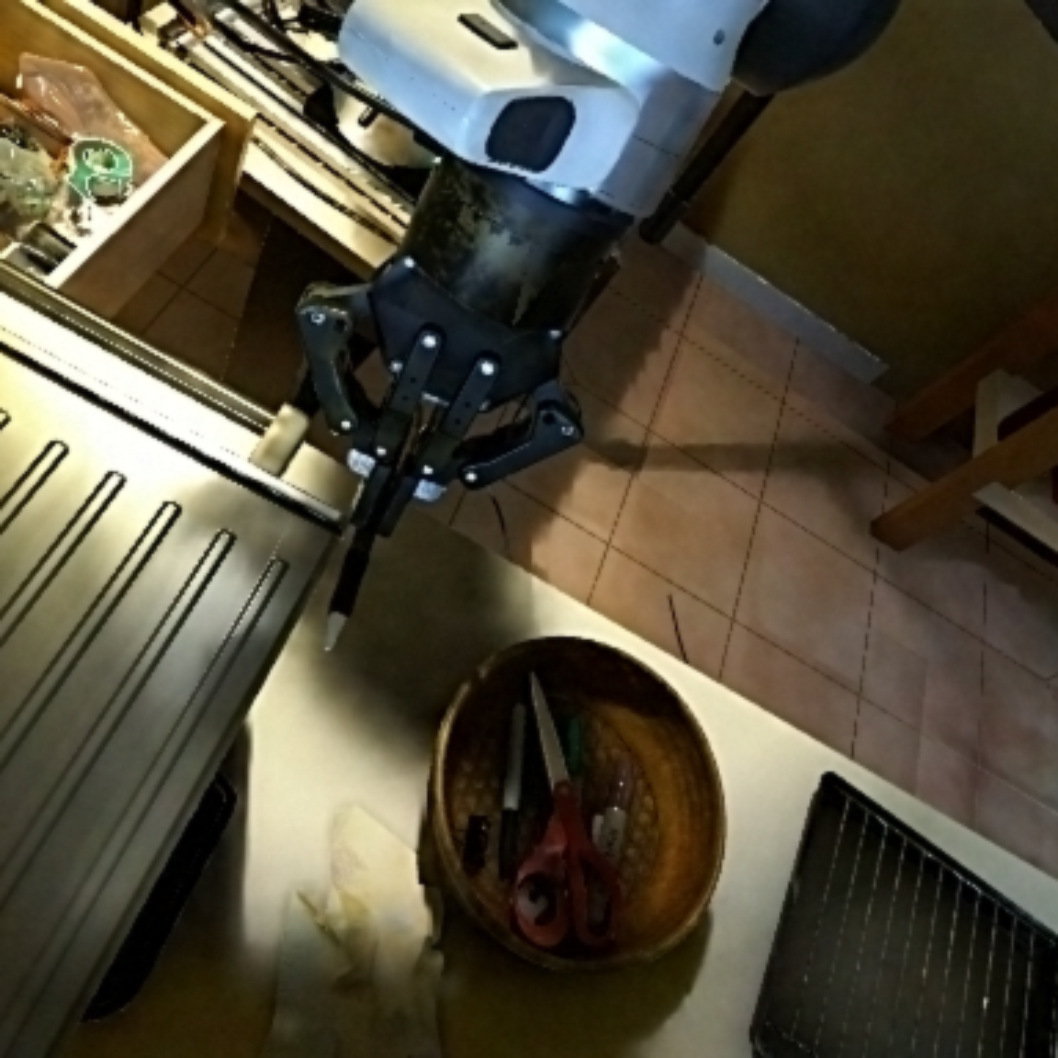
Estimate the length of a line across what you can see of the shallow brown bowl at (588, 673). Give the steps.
True size ≈ 24.7 cm
Edge pixels: (577, 637), (577, 972)
Apparent size = 972 − 637 = 335 px
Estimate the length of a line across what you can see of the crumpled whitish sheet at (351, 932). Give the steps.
True size ≈ 10.7 cm
Edge pixels: (287, 930), (440, 935)
Apparent size = √((440 − 287)² + (935 − 930)²) = 153 px
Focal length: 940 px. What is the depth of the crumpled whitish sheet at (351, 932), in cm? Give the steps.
Depth = focal length × true size ÷ apparent size = 940 × 10.7 ÷ 153 = 65.7 cm
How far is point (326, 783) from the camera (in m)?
0.680
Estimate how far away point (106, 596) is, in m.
0.421
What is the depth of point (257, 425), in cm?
51.1
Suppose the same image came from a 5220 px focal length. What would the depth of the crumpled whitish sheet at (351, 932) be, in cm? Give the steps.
Depth = focal length × true size ÷ apparent size = 5220 × 10.7 ÷ 153 = 365.1 cm
